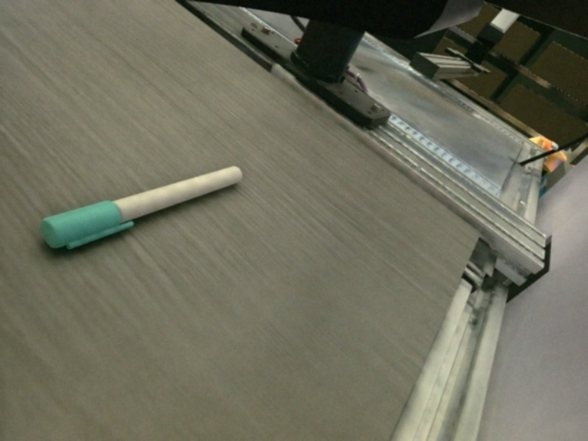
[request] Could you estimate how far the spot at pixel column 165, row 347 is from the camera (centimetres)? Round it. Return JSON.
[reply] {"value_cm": 13}
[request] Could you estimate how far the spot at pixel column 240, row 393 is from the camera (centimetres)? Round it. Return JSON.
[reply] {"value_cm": 13}
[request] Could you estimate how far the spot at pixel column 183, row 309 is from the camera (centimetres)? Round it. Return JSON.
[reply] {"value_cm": 15}
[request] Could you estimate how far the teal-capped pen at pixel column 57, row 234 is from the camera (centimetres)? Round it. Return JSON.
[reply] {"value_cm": 13}
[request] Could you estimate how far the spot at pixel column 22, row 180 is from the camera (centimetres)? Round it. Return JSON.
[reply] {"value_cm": 16}
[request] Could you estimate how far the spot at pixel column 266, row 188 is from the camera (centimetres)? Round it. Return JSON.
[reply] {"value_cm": 23}
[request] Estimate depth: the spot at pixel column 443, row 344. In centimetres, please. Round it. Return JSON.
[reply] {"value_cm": 22}
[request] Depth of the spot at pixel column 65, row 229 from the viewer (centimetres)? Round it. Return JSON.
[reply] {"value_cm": 14}
